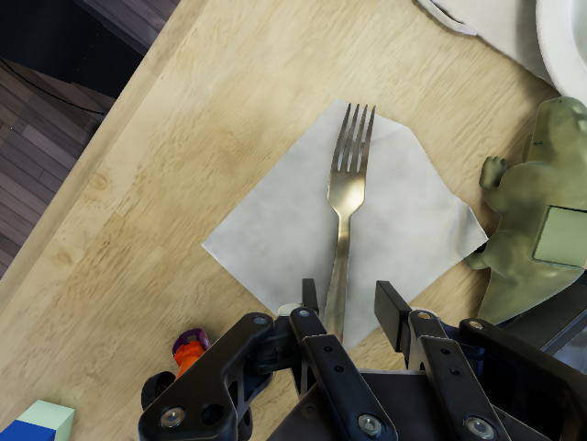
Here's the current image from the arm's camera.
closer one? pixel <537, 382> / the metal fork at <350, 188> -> pixel <537, 382>
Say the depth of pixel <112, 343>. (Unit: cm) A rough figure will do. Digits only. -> 23
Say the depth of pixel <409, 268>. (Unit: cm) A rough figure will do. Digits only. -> 21
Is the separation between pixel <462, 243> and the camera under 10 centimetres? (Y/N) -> N
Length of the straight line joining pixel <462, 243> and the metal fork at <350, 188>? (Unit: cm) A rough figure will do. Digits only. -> 9
